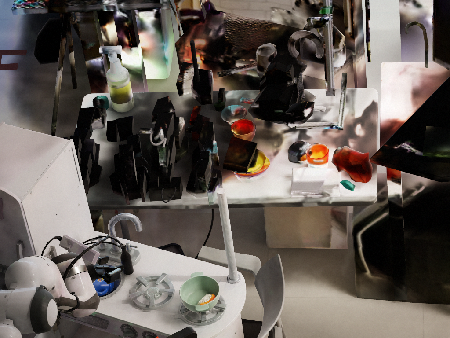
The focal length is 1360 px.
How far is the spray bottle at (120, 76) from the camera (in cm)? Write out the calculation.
Physical span ≈ 8.4 cm
Opposite edges: (107, 80), (129, 75)
Span in pixels = sqrt((129 - 107)^2 + (80 - 75)^2) = 23 px
Distance = focal length * physical span / span in pixels = 1360 * 8.4 / 23 = 496.7 cm
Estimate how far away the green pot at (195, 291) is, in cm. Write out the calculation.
Physical span ≈ 12.3 cm
Opposite edges: (186, 308), (213, 278)
Span in pixels = sqrt((213 - 186)^2 + (308 - 278)^2) = 40 px
Distance = focal length * physical span / span in pixels = 1360 * 12.3 / 40 = 418.2 cm
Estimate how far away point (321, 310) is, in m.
5.15
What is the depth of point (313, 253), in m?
5.37
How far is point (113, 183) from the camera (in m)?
4.86
